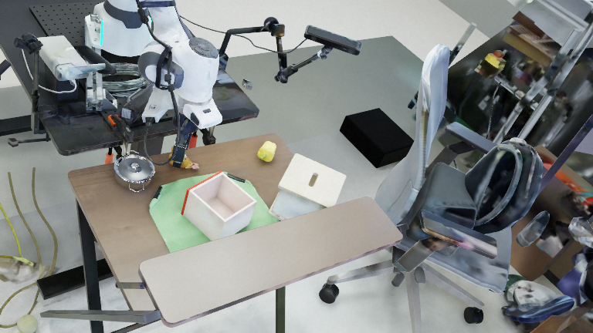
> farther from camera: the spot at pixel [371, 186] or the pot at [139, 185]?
The spot at pixel [371, 186].
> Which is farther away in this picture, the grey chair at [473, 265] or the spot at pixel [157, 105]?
The grey chair at [473, 265].
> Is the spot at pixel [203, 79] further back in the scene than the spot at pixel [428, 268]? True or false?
False.
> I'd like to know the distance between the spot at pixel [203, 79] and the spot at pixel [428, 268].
137 cm.
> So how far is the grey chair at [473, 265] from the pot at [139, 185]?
120 cm.
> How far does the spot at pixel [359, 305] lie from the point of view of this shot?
230 cm.
